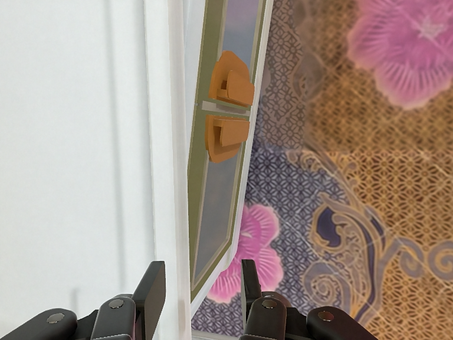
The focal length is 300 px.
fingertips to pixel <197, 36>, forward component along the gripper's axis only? 7.3 cm
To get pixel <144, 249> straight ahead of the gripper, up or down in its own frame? down
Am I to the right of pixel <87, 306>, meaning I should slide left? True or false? true
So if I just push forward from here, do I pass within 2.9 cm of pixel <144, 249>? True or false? false
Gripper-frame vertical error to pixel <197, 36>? up by 13.6 cm
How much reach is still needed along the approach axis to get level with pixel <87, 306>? 7.0 cm
